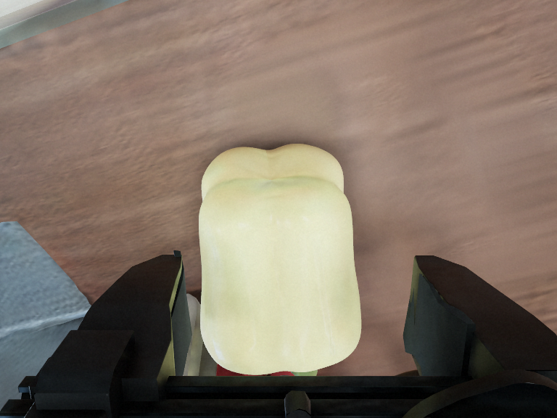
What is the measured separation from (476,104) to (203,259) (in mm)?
81

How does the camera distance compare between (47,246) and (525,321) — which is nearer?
(525,321)

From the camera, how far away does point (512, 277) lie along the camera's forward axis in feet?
0.596

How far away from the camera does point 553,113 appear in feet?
0.467

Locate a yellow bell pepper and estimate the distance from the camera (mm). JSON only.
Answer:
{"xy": [271, 207], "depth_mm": 122}

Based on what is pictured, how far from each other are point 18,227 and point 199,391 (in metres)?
0.103

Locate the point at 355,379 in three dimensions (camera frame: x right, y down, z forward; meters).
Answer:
(0.013, 0.030, 0.094)

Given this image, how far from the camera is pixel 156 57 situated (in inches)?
5.20

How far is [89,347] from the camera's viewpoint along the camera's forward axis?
88 millimetres

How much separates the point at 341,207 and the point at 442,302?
0.107 feet

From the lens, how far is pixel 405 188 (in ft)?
0.518

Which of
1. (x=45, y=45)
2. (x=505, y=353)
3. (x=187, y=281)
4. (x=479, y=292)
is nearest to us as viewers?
(x=505, y=353)

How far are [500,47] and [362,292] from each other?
0.300 feet

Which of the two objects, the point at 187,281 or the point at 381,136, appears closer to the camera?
the point at 381,136

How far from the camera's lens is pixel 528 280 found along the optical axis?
183 mm

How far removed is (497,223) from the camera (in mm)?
167

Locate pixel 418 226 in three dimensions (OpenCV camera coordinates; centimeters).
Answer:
(4.4, 0.6, 16.7)

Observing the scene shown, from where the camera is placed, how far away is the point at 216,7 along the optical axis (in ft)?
0.408
